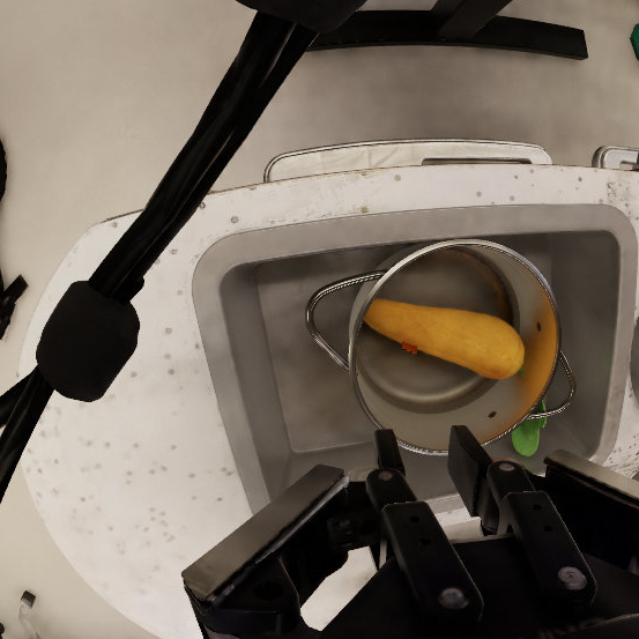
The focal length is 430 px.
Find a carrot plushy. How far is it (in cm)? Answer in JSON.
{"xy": [452, 334], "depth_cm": 25.3}
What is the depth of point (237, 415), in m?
0.220
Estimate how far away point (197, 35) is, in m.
0.548
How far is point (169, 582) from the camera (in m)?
0.267
